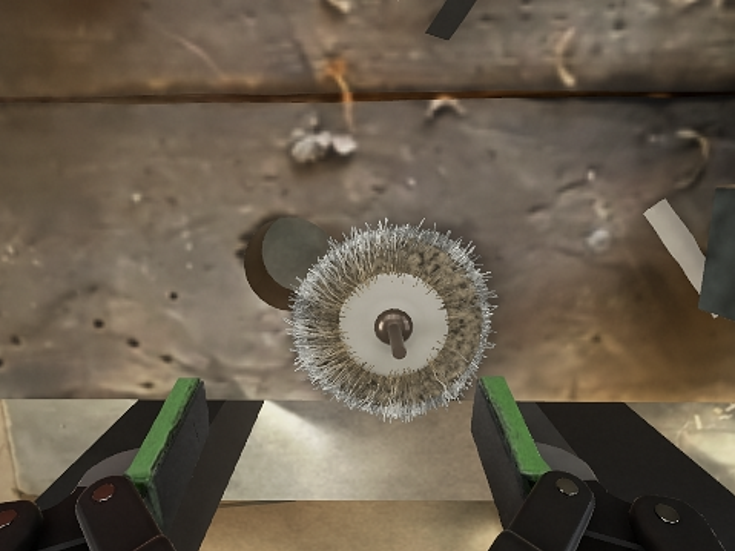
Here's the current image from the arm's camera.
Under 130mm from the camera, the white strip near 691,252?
no

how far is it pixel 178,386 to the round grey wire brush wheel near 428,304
121mm

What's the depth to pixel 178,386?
135mm

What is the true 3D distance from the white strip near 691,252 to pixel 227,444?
663mm

